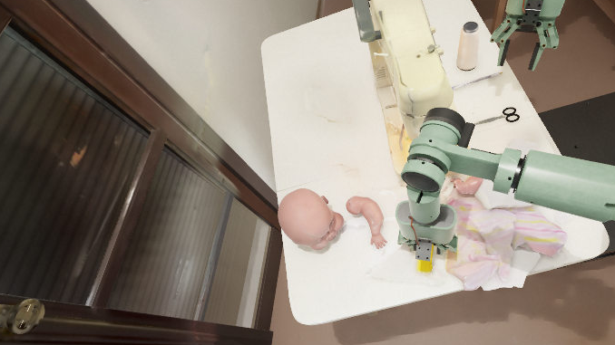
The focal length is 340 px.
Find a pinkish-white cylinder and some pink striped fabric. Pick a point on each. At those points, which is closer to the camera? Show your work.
Pinkish-white cylinder: at (468, 45), depth ≈ 86.9 cm
Pink striped fabric: at (470, 264), depth ≈ 70.6 cm
Comparison: 70.6 < 86.9
Answer: pink striped fabric
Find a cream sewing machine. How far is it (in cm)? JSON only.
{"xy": [408, 28], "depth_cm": 65.8}
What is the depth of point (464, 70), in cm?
94.4
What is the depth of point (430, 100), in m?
0.609
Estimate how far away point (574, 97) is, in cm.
164.1
